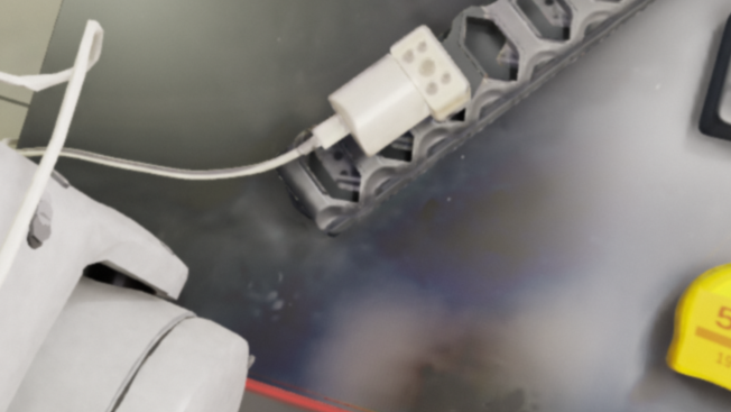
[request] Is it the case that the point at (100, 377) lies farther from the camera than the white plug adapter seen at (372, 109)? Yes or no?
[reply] no
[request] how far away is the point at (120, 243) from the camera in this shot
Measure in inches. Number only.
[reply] 9.7
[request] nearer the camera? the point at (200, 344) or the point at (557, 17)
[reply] point at (200, 344)
